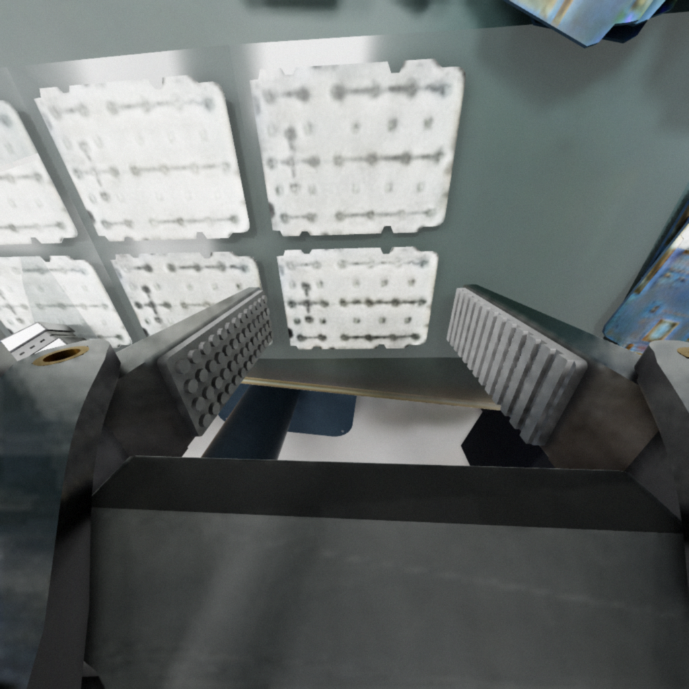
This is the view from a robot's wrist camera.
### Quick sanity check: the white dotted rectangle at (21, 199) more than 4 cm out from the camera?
Yes

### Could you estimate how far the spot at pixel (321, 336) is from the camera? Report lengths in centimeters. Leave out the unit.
11.8

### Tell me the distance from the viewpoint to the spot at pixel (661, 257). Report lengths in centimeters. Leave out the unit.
9.3

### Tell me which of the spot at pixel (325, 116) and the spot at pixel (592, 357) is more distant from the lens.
spot at pixel (325, 116)

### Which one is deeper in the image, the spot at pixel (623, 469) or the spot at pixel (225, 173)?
spot at pixel (225, 173)

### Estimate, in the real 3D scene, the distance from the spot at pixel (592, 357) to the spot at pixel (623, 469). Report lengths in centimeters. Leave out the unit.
1.7

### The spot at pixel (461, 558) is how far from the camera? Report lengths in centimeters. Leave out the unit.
1.7

